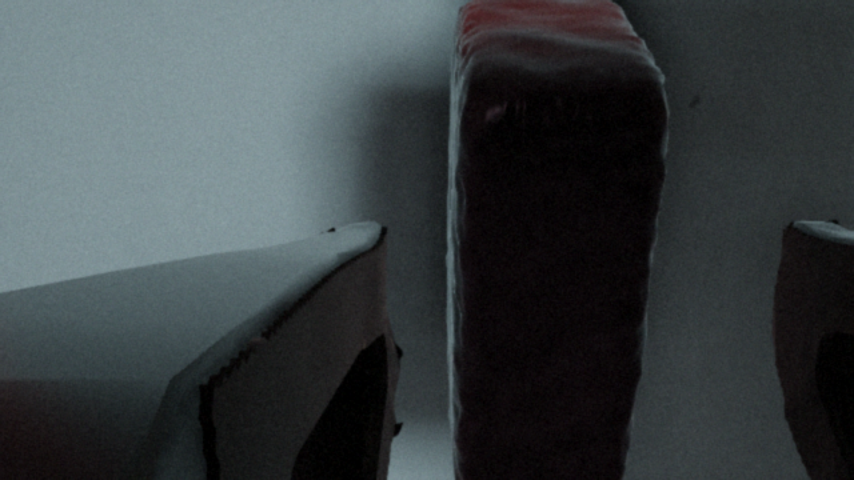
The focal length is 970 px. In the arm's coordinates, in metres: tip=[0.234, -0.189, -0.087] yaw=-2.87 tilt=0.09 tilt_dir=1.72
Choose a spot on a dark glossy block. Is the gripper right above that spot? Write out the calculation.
Dark glossy block: at (522, 148)
Going straight down, the gripper lands at: (566, 223)
Error right in the image ≈ -0.005 m
Error up in the image ≈ 0.010 m
Image right, in the arm's axes = (cos(yaw), sin(yaw)) = (cos(-2.87), sin(-2.87)) = (-0.963, -0.268)
Image up, in the arm's axes = (-sin(yaw), cos(yaw)) = (0.268, -0.963)
Move = error right × image right + error up × image up = -0.005 × (-0.963, -0.268) + 0.010 × (0.268, -0.963) = (0.007, -0.008) m
New position = tip + move = (0.234, -0.189) + (0.007, -0.008) = (0.241, -0.197) m
Length of the move = √(0.007² + (-0.008)²) = 0.011 m
Lined up (within 0.02 m)? 0.011 < 0.02, so yes
